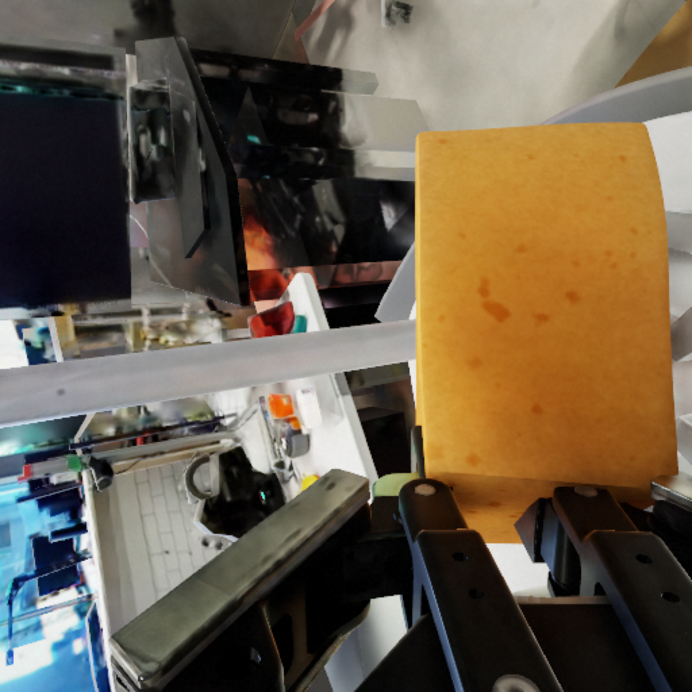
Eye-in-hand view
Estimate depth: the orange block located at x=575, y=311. 12.8 centimeters
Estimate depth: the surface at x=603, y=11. 116.4 centimeters
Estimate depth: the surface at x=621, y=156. 13.7 centimeters
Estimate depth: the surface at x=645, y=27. 109.3 centimeters
